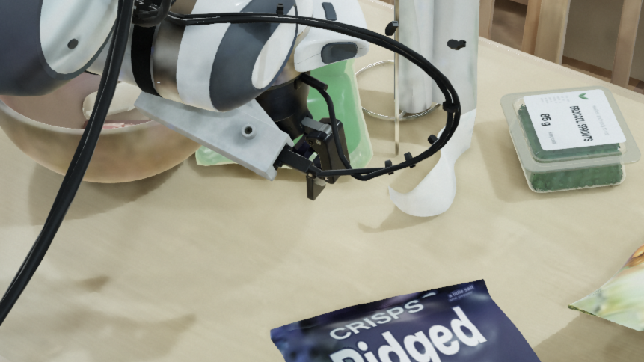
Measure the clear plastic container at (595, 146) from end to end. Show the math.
Actual span ≈ 13.4 cm
Endpoints: (513, 144), (630, 131)
Apparent span = √((630 − 513)² + (144 − 131)²) = 118 px
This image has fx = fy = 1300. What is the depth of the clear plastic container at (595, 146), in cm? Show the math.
Depth = focal length × actual span ÷ apparent span = 1300 × 13.4 ÷ 118 = 147.6 cm
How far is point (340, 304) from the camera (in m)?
1.30
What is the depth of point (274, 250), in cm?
136.3
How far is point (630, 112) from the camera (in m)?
1.56
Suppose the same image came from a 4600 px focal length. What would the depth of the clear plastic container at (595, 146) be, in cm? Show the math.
Depth = focal length × actual span ÷ apparent span = 4600 × 13.4 ÷ 118 = 522.4 cm
